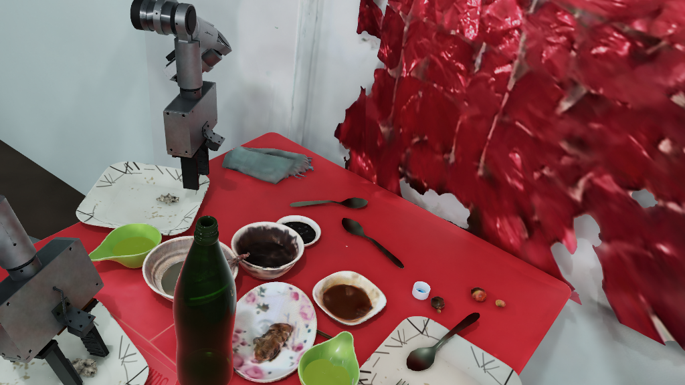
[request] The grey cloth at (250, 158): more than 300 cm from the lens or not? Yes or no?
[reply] no
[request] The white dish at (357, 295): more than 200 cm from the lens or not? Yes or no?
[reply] no
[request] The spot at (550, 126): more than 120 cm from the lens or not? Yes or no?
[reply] no
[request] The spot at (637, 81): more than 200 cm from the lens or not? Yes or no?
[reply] no
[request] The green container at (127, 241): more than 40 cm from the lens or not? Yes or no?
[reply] yes
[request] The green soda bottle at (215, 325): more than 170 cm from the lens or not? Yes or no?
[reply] no
